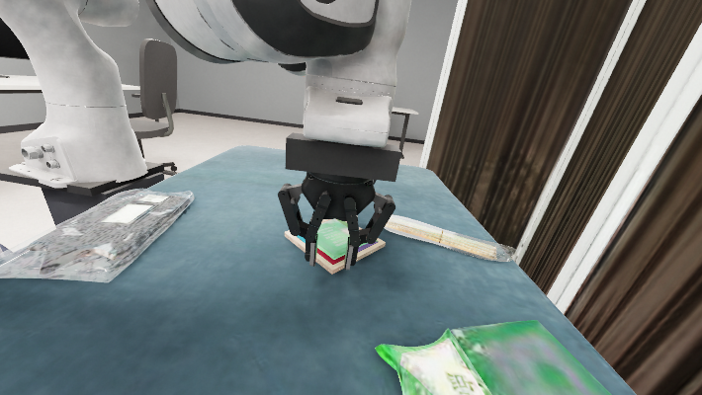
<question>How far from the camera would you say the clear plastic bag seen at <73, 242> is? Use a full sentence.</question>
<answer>The clear plastic bag seen at <73, 242> sits 0.316 m from the camera.</answer>
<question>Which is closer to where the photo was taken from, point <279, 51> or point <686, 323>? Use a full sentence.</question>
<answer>Between point <279, 51> and point <686, 323>, the one that comes first in depth is point <279, 51>.</answer>
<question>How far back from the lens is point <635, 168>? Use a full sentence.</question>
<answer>The range from the camera to point <635, 168> is 0.550 m.</answer>
